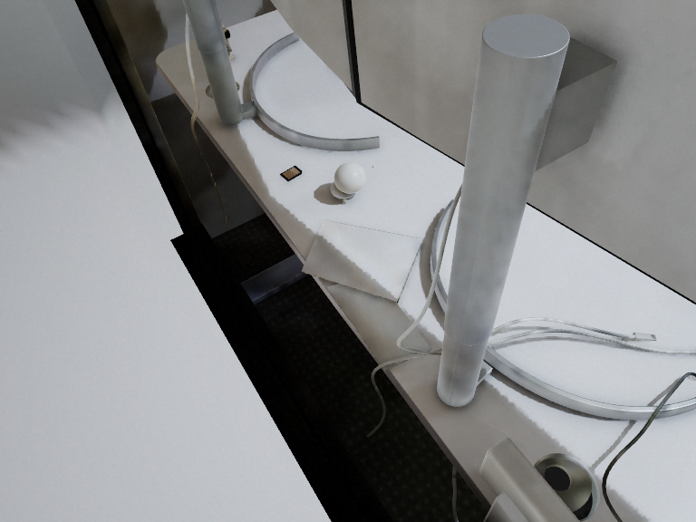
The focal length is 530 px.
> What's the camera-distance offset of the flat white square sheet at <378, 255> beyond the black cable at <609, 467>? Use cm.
22.4 cm.
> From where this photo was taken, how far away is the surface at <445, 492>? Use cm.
130.9 cm.
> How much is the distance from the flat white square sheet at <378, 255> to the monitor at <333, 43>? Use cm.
28.5 cm.
